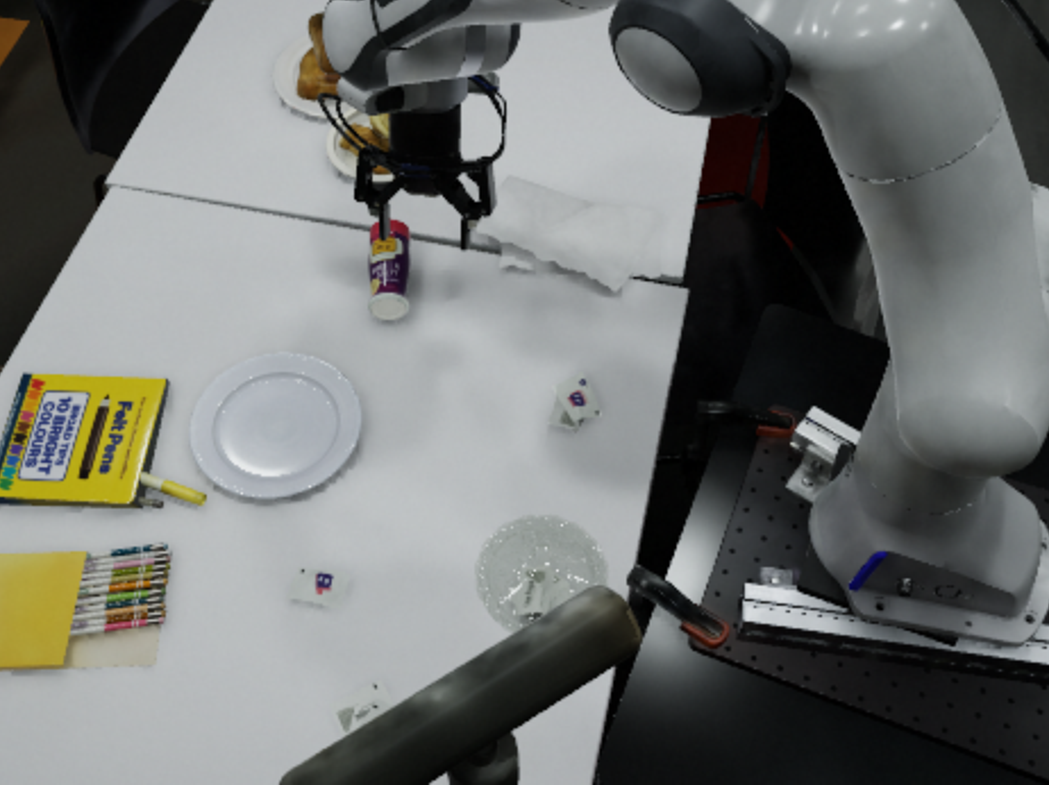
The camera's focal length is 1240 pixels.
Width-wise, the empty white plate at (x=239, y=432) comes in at 0.19 metres.
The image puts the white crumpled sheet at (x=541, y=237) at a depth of 1.52 metres.
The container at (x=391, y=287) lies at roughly 1.43 metres from the camera.
